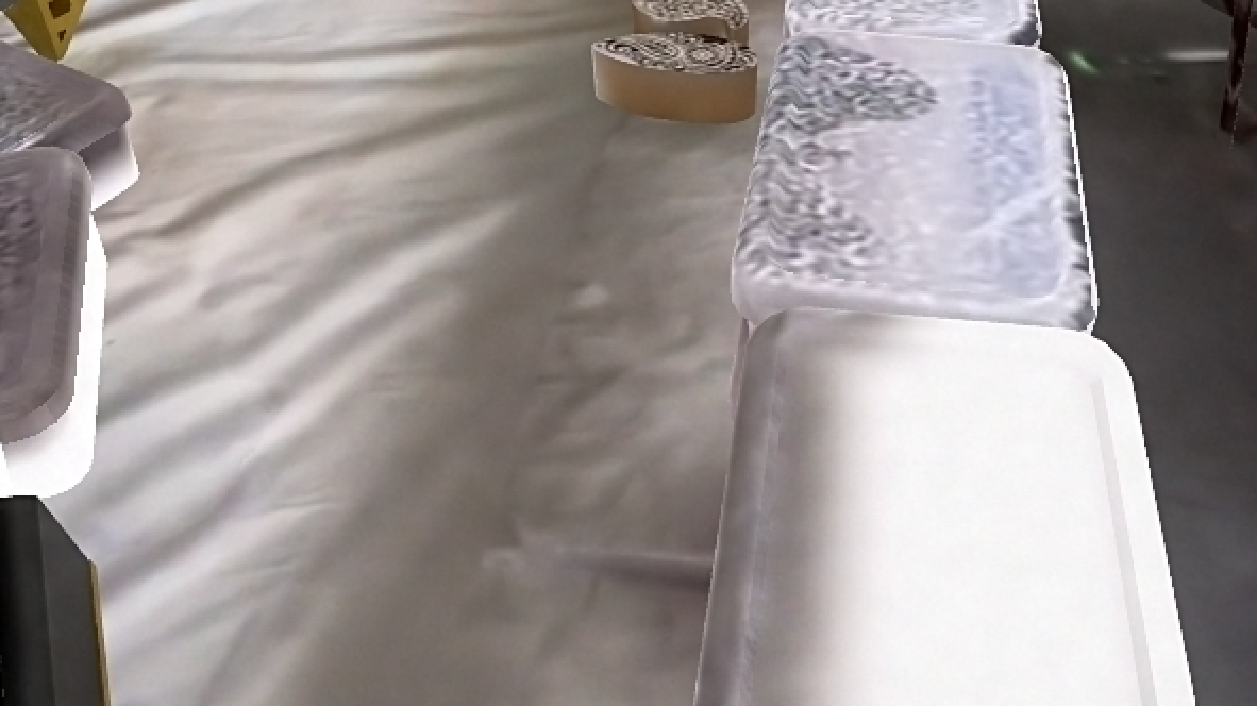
<question>Does the floral wooden stamp @ column 673, row 58 surpass 0.9in in width? Return a boolean.</question>
<answer>true</answer>
<question>depth from camera for the packed box @ column 947, row 475
[inches] Leave out the unit.</question>
<answer>9.6</answer>
<question>Need to know how long the floral wooden stamp @ column 673, row 58 is before moving on. [inches] Leave out the unit.</question>
<answer>3.3</answer>
